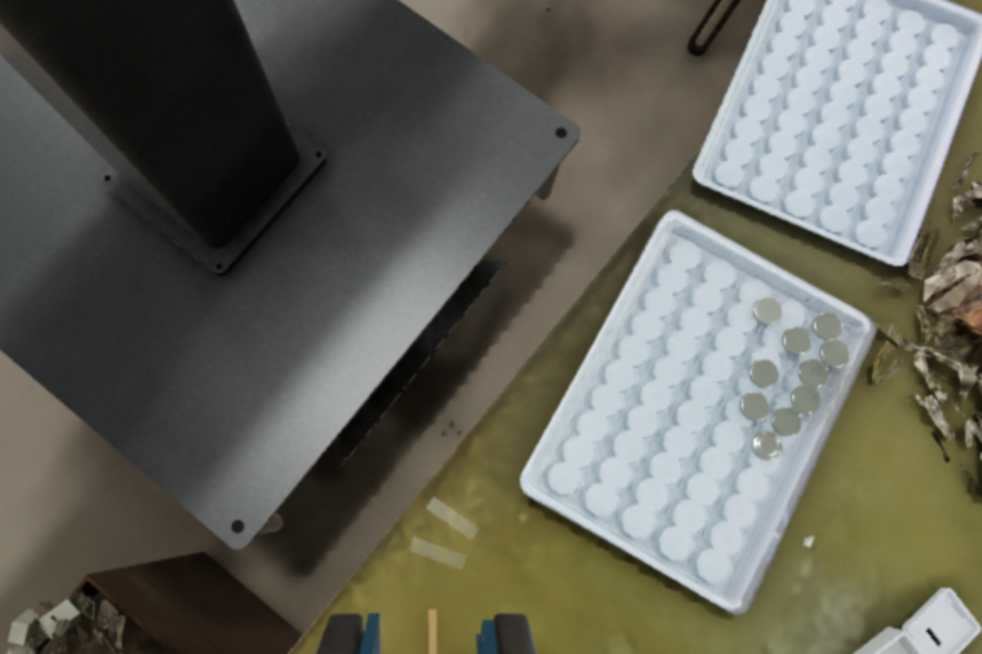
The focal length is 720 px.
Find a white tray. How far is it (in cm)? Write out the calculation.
Pixel: (882, 82)
Edge pixels: (739, 62), (949, 144)
Span in the image = √((949 - 739)² + (144 - 62)²) = 225 px
True span ≈ 9.5 cm
Distance = focal length · true span / span in the image = 720 · 9.5 / 225 = 30.4 cm
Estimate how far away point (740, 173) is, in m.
0.312
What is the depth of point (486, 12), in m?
1.133
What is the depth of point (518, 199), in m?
0.773
